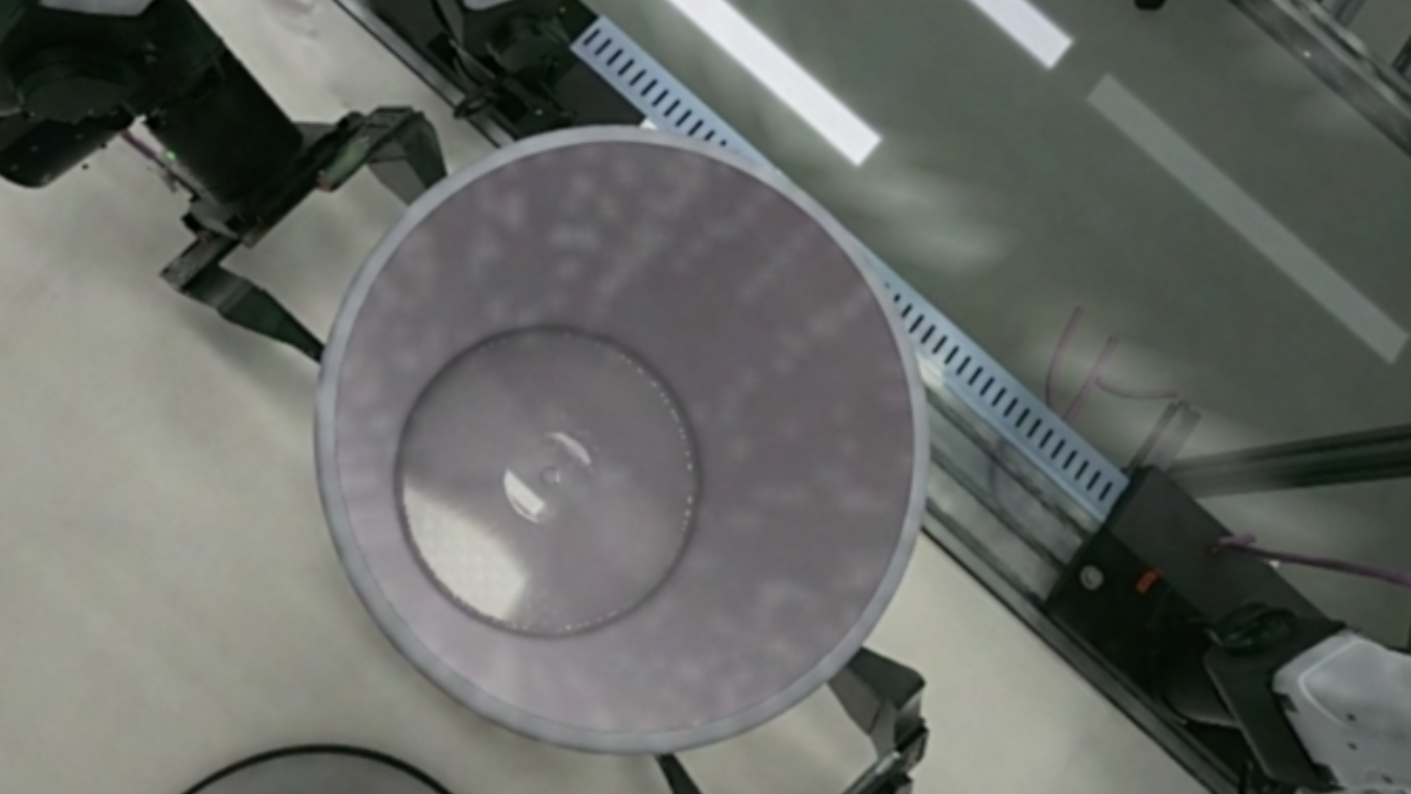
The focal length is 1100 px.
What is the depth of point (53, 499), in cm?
64.3
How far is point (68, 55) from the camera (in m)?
0.45
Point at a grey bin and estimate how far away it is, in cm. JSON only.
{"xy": [677, 564], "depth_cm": 69.1}
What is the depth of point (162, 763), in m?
0.62
